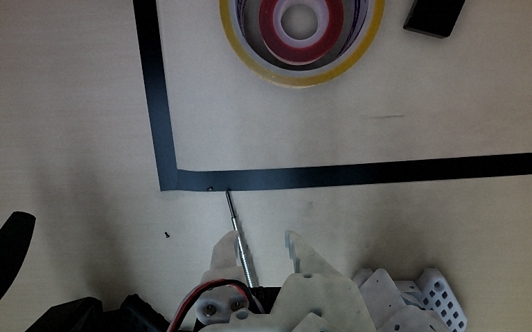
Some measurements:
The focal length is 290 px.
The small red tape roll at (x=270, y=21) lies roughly 14 centimeters from the fingertips.
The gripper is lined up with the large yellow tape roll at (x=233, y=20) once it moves 2 centimeters left and 13 centimeters up.
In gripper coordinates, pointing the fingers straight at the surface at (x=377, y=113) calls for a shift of 9 centimeters right and 7 centimeters up.
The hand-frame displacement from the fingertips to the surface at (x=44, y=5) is 16 centimeters left, 15 centimeters up and 7 centimeters forward.
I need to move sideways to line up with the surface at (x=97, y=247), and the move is 15 centimeters left.
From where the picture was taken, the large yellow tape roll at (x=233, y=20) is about 17 centimeters away.
